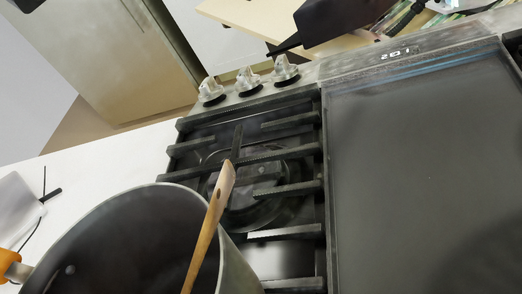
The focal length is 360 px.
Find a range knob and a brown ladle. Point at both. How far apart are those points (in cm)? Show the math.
Range knob: pixel (211, 86), depth ≈ 66.3 cm
Brown ladle: pixel (228, 170), depth ≈ 23.7 cm
Offset in the image plane ≈ 14.5 cm
Depth offset = 66.3 - 23.7 = 42.6 cm
Distance = √(offset in the image plane² + depth offset²) = √(14.5² + 42.6²) = 45.0 cm
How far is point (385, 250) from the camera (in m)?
0.338
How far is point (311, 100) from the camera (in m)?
0.546
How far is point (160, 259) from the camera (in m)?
0.388
